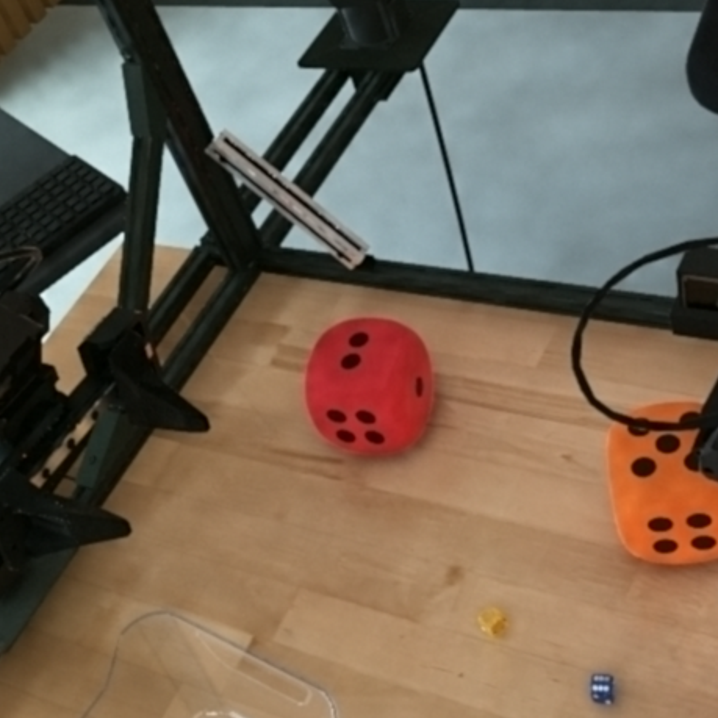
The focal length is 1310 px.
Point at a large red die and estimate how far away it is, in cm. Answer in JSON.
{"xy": [379, 357], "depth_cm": 98.2}
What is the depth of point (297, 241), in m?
2.465
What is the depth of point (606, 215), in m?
2.254
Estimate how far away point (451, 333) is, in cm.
109.2
